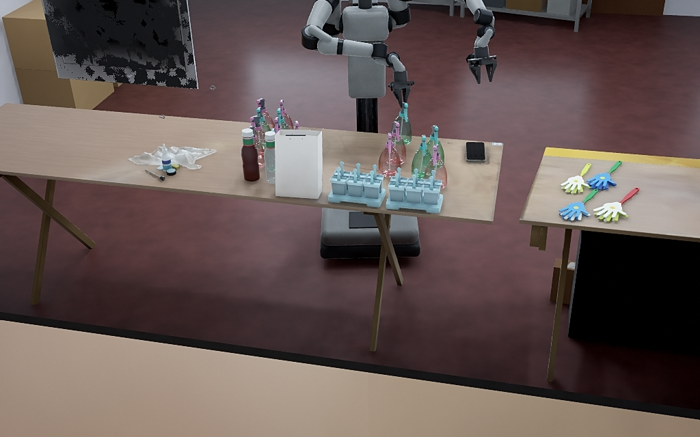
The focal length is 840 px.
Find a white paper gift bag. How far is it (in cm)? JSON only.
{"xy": [307, 172], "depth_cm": 315.4}
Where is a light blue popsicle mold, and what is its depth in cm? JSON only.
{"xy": [370, 202], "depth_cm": 311.5}
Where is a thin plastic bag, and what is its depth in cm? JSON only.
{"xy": [183, 157], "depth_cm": 346.3}
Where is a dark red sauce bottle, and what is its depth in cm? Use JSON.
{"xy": [251, 165], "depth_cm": 327.5}
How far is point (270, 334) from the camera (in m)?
3.676
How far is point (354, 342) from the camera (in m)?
3.617
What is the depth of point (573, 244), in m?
4.216
